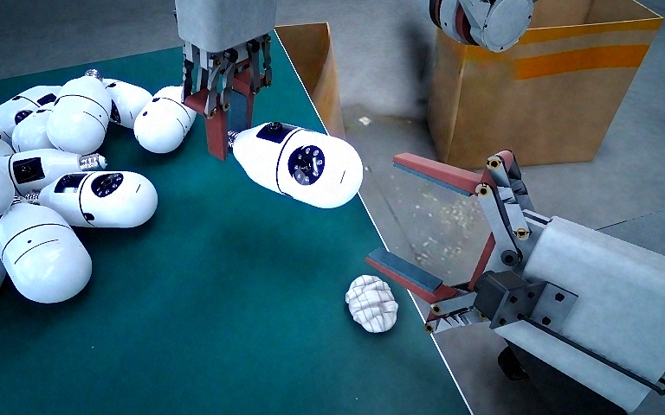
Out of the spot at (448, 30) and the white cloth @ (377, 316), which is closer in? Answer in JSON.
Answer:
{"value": "white cloth @ (377, 316)"}
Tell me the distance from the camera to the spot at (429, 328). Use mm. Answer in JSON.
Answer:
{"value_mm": 297}
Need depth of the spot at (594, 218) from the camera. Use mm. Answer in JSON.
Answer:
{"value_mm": 1325}
